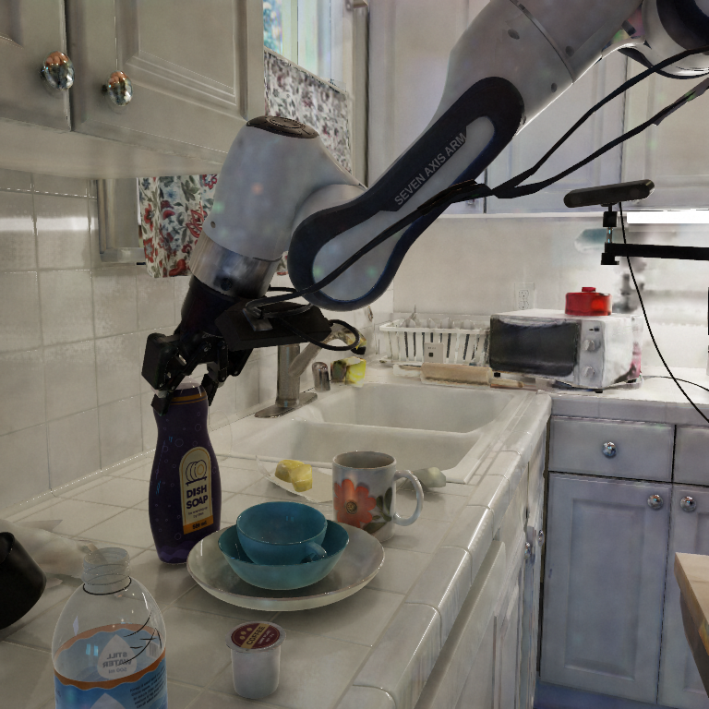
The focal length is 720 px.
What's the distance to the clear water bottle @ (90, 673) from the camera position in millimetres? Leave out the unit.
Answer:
384
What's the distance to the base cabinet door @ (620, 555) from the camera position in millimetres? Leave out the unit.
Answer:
1876
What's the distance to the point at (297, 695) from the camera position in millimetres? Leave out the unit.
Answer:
601
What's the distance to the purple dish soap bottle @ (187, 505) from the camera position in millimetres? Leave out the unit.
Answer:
848
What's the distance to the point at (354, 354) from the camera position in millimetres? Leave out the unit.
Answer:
2286
